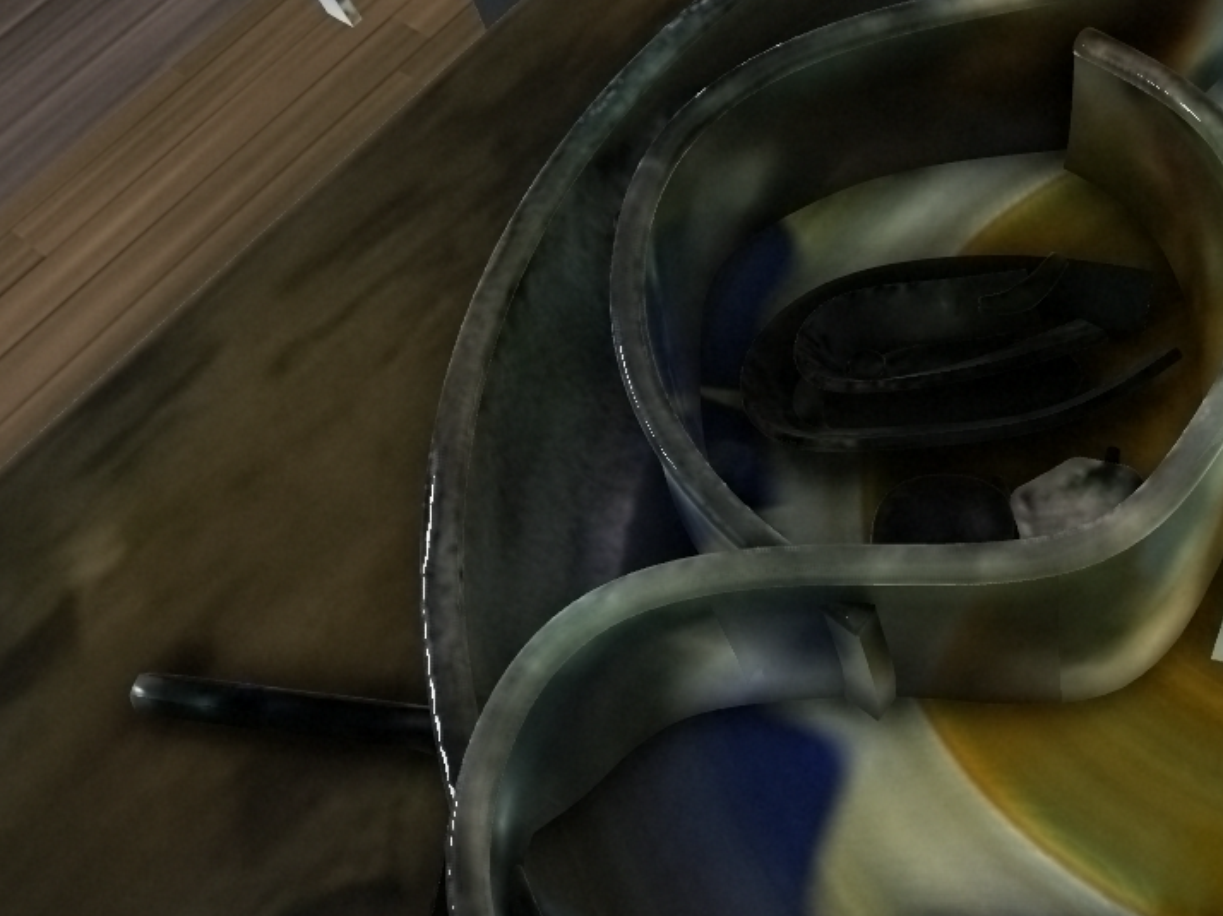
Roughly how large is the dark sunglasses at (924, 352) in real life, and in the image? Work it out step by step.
True size ≈ 6.9 cm
Edges: (741, 373), (1143, 328)
Size in the image = √((1143 − 741)² + (373 − 328)²) = 405 px
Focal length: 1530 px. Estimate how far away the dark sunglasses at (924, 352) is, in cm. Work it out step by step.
Distance = focal length × true size ÷ size in the image = 1530 × 6.9 ÷ 405 = 26.1 cm
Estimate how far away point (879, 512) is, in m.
0.244
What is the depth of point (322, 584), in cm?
26.9
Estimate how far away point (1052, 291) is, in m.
0.265
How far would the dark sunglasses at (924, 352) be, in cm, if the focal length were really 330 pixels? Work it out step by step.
Distance = focal length × true size ÷ size in the image = 330 × 6.9 ÷ 405 = 5.6 cm
